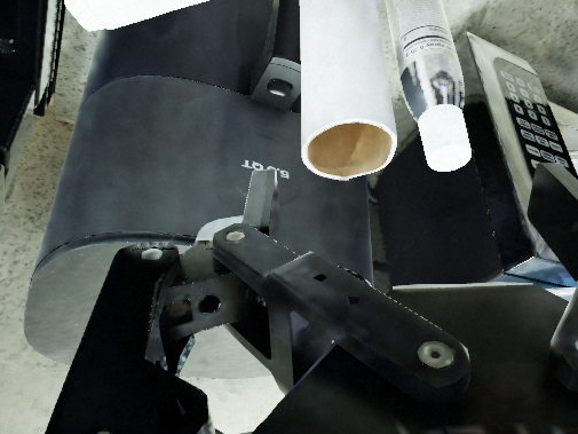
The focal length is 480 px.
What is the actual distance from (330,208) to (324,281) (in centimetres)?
27.2

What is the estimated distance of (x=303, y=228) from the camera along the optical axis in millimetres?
341

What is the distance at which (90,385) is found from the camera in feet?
0.265

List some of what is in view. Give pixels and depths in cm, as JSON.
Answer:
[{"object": "spray bottle", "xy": [421, 37], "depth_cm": 39.0}, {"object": "paper towel roll", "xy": [354, 100], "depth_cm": 22.3}]

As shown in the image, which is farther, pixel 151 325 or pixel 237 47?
pixel 237 47

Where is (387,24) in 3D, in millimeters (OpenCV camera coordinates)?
(105, -204, 494)

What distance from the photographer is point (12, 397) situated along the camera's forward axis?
0.471m

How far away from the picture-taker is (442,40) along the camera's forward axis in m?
0.387

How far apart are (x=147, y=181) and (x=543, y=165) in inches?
9.44

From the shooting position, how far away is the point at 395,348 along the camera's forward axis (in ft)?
0.251

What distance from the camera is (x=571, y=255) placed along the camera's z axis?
0.132m

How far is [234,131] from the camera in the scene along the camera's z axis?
13.91 inches

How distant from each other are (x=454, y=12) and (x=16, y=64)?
43.0cm

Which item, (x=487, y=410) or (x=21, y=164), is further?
(x=21, y=164)

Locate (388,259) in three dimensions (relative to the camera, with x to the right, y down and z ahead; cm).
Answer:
(10.9, 4.6, 52.0)

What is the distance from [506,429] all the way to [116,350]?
64 millimetres

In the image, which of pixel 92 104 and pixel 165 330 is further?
pixel 92 104

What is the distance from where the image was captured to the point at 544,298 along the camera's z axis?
0.095 meters
